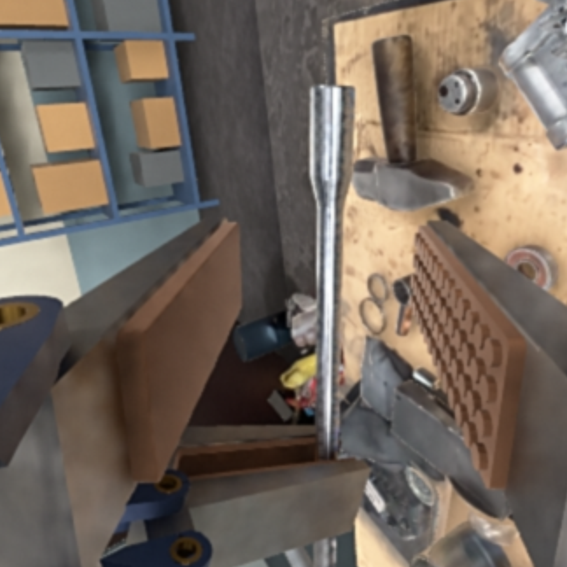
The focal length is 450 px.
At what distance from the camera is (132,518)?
10.4cm

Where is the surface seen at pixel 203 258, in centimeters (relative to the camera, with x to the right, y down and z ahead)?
(-1.2, -0.5, 7.6)

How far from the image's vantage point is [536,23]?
8.15 inches

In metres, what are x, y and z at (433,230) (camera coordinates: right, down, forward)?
(0.032, -0.012, 0.091)

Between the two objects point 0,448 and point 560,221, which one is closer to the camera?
point 0,448

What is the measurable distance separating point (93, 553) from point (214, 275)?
42 mm

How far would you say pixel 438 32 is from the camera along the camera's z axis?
0.350 m

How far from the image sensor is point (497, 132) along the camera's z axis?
33.2cm

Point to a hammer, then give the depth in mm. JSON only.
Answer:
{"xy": [419, 177], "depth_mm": 372}

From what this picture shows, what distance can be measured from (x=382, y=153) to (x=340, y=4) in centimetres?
122.3

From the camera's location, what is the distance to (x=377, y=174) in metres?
0.413

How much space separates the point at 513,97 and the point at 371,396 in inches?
14.14

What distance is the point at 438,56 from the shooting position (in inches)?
14.08

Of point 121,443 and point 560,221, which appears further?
point 560,221

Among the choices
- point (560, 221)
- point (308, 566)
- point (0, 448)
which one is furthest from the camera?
point (560, 221)

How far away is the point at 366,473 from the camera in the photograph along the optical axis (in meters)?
0.141

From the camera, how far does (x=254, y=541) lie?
0.415 ft

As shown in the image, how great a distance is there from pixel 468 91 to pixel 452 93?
13 millimetres
